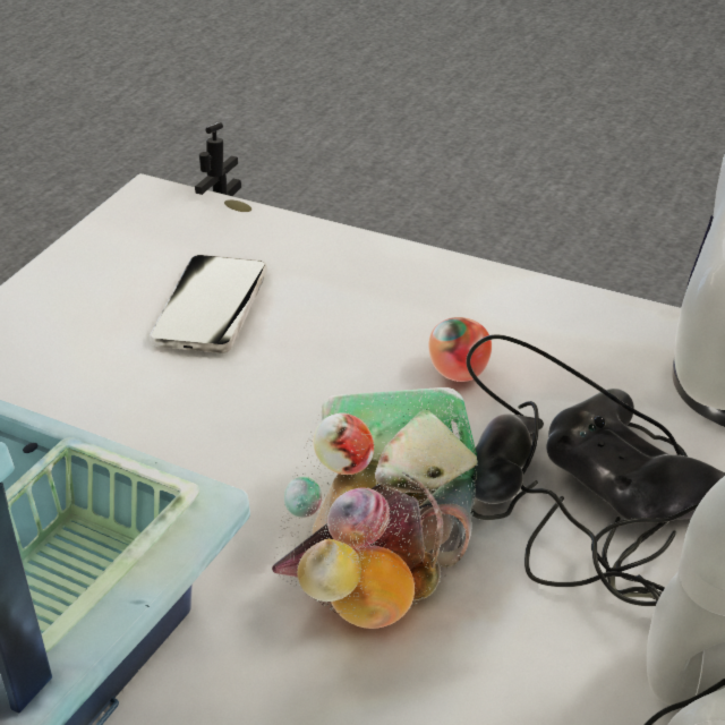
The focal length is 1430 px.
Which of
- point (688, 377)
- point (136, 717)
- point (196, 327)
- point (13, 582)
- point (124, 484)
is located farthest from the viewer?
point (196, 327)

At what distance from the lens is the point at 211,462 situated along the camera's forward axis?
1.25m

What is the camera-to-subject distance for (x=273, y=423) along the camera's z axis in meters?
1.29

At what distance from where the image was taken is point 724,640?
95.6 cm

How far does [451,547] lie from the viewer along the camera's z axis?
1.16 metres

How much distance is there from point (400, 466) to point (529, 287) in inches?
15.27

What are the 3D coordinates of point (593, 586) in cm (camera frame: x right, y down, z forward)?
(18.0, 17.5, 112.2)

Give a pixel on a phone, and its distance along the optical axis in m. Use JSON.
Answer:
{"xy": [185, 324], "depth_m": 1.400}

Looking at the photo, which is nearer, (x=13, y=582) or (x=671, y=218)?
(x=13, y=582)

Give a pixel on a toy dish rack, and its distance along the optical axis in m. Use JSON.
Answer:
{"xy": [135, 546], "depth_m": 1.019}

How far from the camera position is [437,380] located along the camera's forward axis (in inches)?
52.61

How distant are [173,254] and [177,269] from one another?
2.9cm

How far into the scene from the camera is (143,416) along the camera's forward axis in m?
1.31

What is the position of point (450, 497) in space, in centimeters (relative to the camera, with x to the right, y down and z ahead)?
(7.0, 10.8, 114.2)

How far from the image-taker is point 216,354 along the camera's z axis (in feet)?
4.52

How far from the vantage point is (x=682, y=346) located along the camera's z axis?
780 millimetres

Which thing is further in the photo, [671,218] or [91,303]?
[671,218]

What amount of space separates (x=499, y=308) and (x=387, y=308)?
0.11 m

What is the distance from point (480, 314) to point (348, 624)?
0.42 meters
